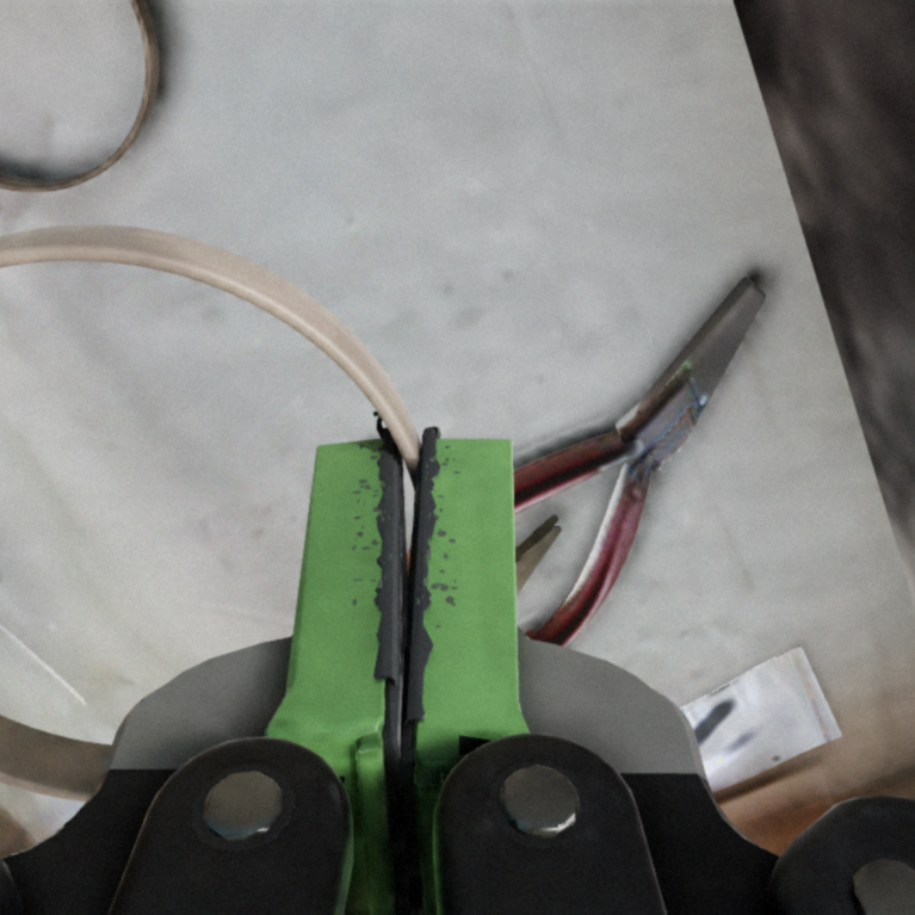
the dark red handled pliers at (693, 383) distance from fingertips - 7 inches
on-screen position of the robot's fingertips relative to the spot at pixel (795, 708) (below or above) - above
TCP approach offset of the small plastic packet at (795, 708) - 5 inches
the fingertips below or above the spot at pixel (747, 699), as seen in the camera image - above
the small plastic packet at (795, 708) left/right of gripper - right
